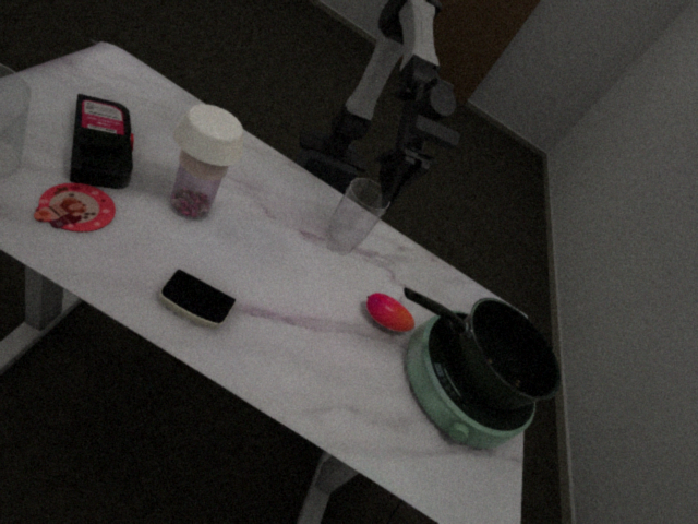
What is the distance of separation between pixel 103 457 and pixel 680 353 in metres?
1.931

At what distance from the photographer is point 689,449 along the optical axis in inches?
58.69

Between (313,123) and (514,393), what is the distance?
226.0cm

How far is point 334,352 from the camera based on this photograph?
872 millimetres

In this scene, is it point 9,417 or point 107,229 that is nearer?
point 107,229

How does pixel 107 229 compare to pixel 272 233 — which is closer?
pixel 107 229

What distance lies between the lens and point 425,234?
2573 millimetres

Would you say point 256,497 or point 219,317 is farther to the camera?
point 256,497

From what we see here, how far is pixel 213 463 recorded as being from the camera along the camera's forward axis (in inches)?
52.61

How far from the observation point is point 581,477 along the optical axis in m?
1.815

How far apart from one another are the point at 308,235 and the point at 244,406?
72.1 cm

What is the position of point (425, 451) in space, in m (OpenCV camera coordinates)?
(0.135, 0.333, 0.827)

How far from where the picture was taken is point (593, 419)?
1926 millimetres

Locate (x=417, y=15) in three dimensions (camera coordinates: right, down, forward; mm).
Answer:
(141, -507, 970)

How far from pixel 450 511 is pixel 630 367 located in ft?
4.888

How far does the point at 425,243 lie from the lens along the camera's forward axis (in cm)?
251.3

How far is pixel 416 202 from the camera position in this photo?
2734 millimetres

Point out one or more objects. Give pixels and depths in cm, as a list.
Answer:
- measuring cup [362, 193]: 96.3 cm
- red round coaster [87, 211]: 81.4 cm
- white bowl [206, 139]: 77.0 cm
- black saucepan [518, 349]: 97.6 cm
- black case [110, 159]: 86.6 cm
